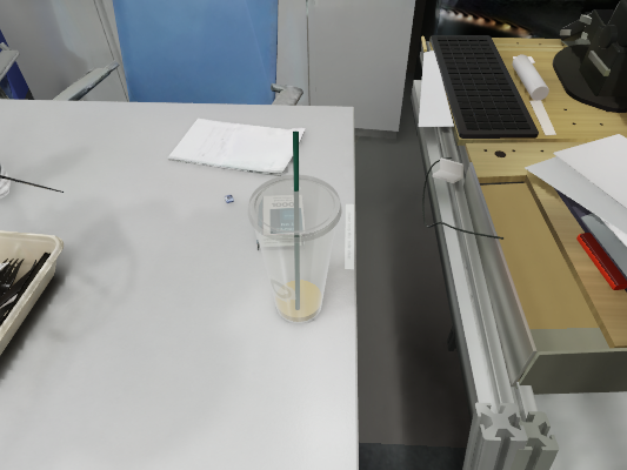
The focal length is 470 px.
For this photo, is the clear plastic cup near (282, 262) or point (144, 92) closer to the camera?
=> the clear plastic cup near (282, 262)
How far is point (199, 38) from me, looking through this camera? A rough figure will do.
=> ~1.15 m
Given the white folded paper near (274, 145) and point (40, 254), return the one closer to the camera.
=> point (40, 254)
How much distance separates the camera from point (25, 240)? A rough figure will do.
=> ~0.64 m
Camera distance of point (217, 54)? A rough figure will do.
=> ~1.15 m
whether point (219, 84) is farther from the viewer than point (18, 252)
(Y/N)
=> Y
